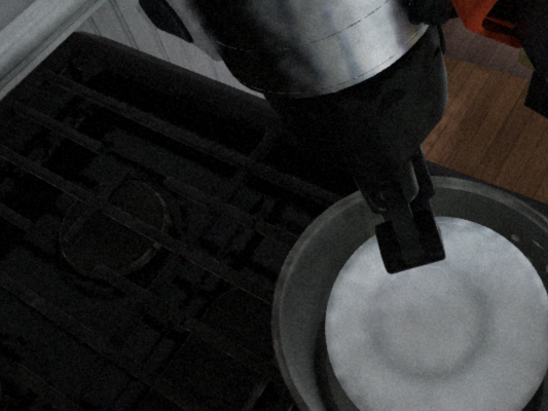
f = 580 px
How far is the spot at pixel (451, 323) from me, looking through this camera? I need it in centimeters.
about 38 centimetres

Distance, the spot at pixel (107, 370) to the spot at pixel (377, 60)? I need it in centimeters.
about 43 centimetres

how far away is the spot at pixel (437, 133) from the spot at pixel (451, 323)
I need it in centimeters.
about 143 centimetres

Which has the larger distance to the camera, the spot at pixel (258, 382) or the spot at pixel (437, 133)?
the spot at pixel (437, 133)

Looking at this photo, what's the depth of the spot at pixel (461, 204)? I need it in centimeters.
about 39 centimetres

I'd like to know the distance between the spot at pixel (59, 381) and the spot at pixel (461, 204). I need it in centimeters.
about 38 centimetres

In this image, which is closer: the spot at pixel (377, 60) or the spot at pixel (107, 370)?
the spot at pixel (377, 60)

Depth estimate for the spot at pixel (59, 381), please. I need it in centimeters.
about 53 centimetres

